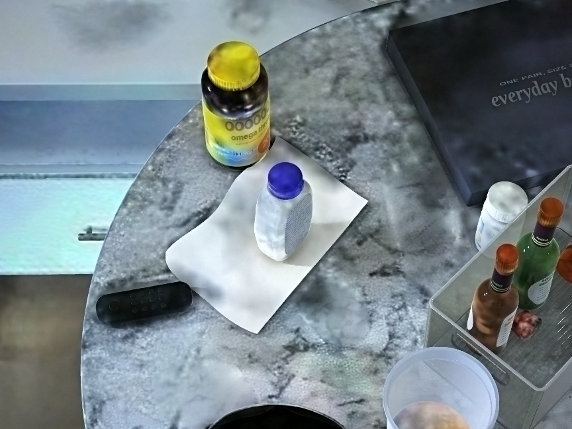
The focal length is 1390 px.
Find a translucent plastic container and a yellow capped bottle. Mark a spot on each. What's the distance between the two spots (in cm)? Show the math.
Translucent plastic container: pixel (424, 428), depth: about 147.7 cm
Yellow capped bottle: pixel (249, 131), depth: about 162.1 cm
Gap in the image plane: about 38.0 cm
Depth gap = 162.1 - 147.7 = 14.4 cm
Straight-line distance = sqrt(gap in the image plane^2 + depth gap^2) = sqrt(38.0^2 + 14.4^2) = 40.6 cm
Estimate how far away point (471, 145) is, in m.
1.675
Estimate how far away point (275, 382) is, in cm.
153.7
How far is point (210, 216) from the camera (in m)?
1.640
